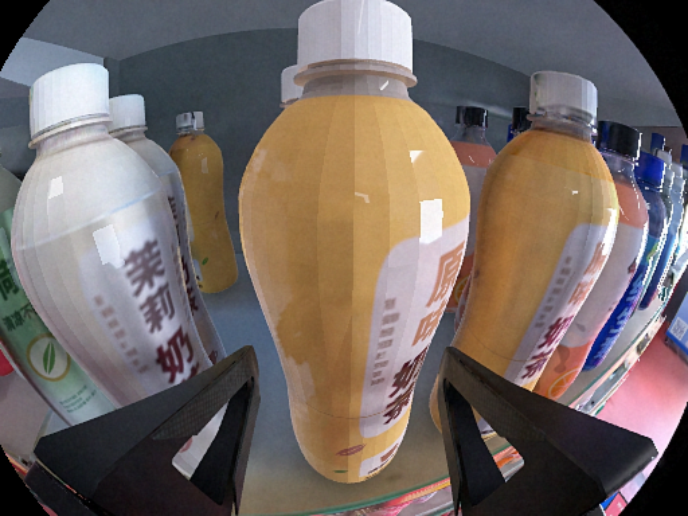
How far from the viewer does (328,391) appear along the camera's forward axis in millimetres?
76

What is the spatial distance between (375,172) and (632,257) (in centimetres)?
15.5

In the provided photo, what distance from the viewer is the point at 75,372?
0.345ft

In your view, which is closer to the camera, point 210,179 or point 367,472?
point 367,472

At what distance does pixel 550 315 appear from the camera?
0.08 m

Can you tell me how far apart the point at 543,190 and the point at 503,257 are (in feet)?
0.10

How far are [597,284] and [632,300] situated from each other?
0.10m

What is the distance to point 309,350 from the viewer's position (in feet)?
0.22

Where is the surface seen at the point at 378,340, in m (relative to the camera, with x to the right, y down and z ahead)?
(0.008, 0.019, 0.060)

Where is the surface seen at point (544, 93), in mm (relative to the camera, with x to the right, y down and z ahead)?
(76, -63, 69)

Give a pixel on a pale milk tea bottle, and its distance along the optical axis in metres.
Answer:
(82,207), 0.045 metres

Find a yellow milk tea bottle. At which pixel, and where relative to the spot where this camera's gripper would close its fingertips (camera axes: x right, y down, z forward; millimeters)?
(336, 268), offset (-3, -37, -44)

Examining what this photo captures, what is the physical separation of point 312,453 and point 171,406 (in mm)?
91

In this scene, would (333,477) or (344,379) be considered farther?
(333,477)

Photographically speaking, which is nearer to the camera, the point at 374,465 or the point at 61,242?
the point at 61,242

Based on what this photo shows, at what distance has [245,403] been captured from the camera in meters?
0.08

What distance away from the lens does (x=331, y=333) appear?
59 millimetres

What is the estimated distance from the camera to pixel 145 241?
64 mm

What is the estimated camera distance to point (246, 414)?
78 mm
